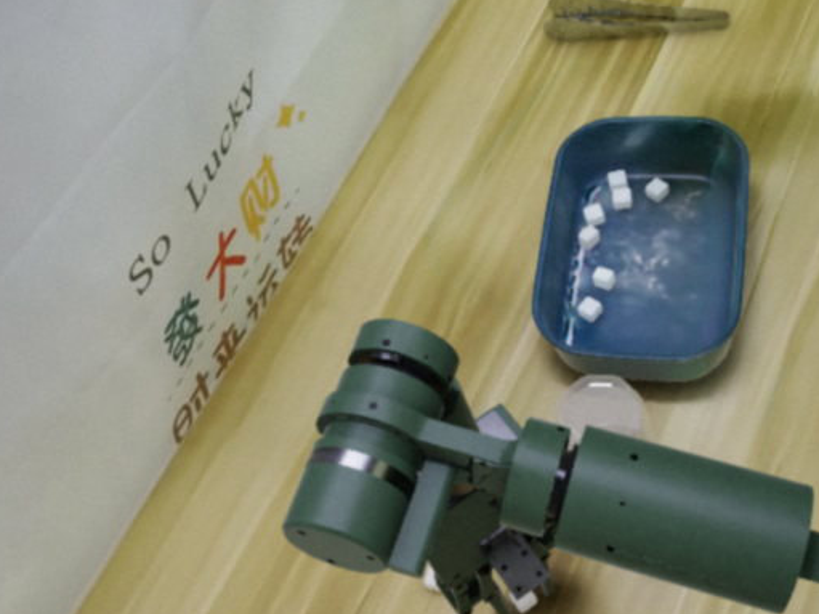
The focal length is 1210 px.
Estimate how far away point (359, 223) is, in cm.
117.2
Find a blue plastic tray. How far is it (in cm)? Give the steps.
Pixel: (702, 169)
Opposite edges: (540, 239), (745, 253)
Apparent span = sqrt((745 - 540)^2 + (253 - 239)^2) = 205 px
Actual span: about 16.9 cm
Distance from the camera = focal length * actual span / apparent span = 1210 * 16.9 / 205 = 99.8 cm
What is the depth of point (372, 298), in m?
1.12
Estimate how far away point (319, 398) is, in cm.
107.5
